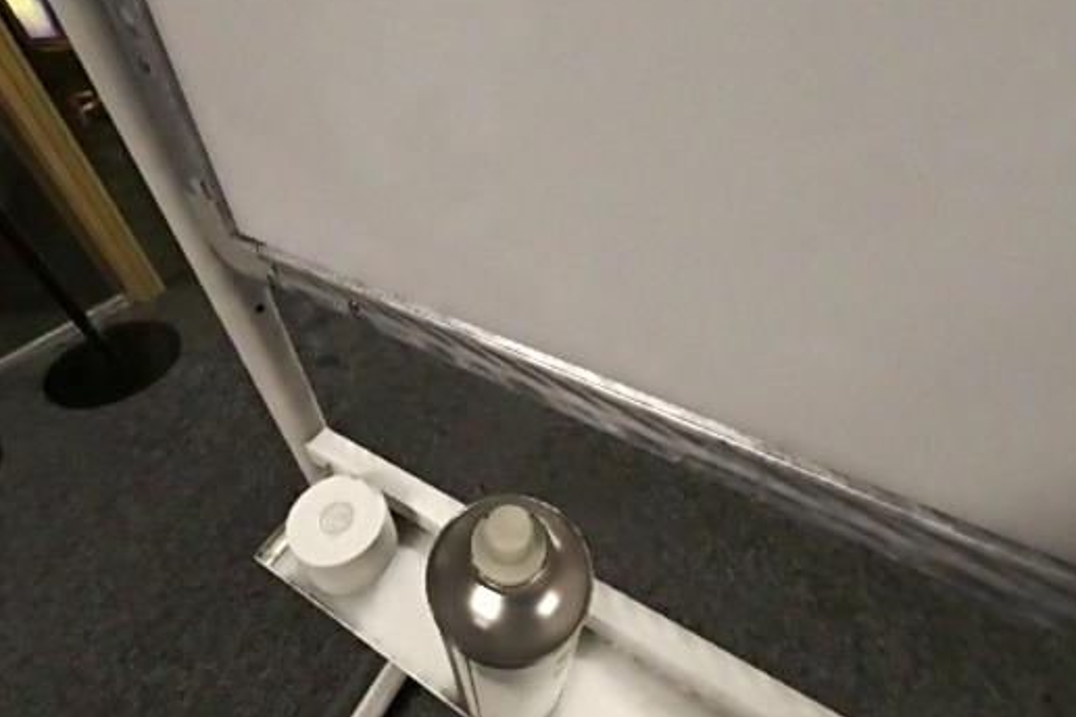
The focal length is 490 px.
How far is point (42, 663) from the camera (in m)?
0.870
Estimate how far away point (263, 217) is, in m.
0.201
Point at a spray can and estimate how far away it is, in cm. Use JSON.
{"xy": [497, 615], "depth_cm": 16.8}
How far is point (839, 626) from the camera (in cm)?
89.9
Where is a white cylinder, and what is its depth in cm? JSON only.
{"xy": [343, 555], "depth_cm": 29.3}
